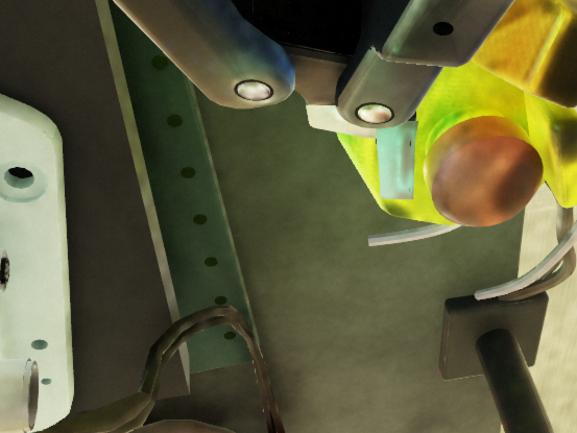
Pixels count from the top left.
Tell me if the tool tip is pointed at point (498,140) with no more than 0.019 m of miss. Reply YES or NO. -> NO.
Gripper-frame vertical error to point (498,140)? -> Up 0.033 m.
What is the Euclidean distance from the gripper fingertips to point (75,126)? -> 0.143 m.
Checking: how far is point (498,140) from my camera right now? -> 0.235 m.
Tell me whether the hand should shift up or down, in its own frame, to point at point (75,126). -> Up.
